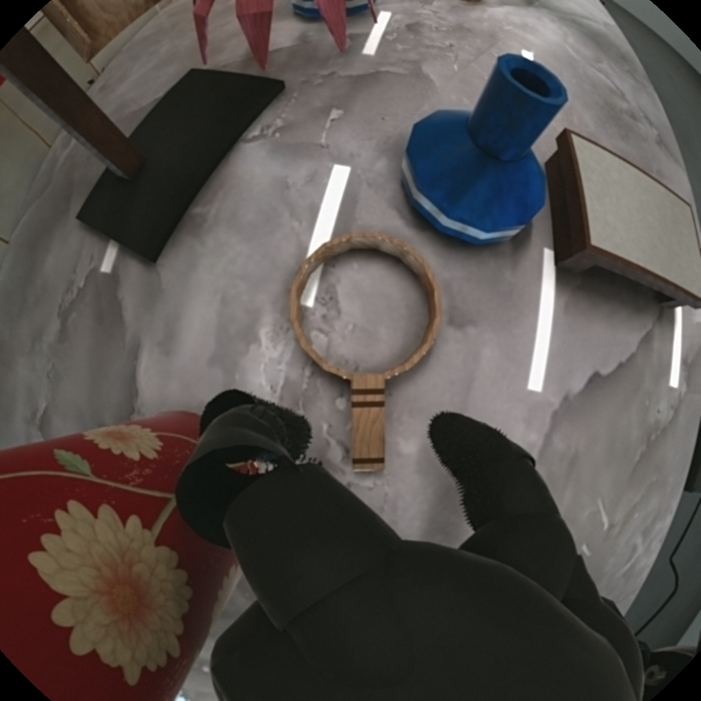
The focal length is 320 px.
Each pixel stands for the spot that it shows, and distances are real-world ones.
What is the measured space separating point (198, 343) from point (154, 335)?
0.106 ft

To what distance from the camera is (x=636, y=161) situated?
0.581 feet

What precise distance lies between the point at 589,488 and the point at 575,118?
304mm

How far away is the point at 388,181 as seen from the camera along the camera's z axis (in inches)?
6.78

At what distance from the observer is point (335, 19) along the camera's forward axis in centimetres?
11.5

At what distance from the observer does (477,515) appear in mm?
75

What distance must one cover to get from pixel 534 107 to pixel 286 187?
5.58 inches

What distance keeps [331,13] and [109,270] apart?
0.715 ft

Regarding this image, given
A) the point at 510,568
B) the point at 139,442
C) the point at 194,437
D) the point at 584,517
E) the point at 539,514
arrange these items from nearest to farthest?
the point at 510,568 < the point at 539,514 < the point at 139,442 < the point at 194,437 < the point at 584,517

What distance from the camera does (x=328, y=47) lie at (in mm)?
180

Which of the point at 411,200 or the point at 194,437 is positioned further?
the point at 411,200

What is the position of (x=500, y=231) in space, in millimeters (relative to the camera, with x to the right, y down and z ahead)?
(79, -63, 146)

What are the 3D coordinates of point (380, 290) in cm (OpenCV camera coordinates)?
(1.6, -3.2, 16.9)

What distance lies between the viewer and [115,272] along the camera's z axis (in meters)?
0.169

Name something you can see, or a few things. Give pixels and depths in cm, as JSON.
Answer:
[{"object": "vase", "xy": [486, 179], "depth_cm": 12.7}, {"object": "lotus", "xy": [252, 22], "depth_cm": 10.4}, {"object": "ring", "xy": [369, 439], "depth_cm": 14.8}, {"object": "rectangular platform", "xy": [608, 227], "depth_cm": 13.0}, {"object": "stand", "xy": [201, 111], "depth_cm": 16.7}]

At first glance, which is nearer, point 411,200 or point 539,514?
point 539,514

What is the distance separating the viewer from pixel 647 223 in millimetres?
131

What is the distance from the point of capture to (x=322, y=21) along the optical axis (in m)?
0.183
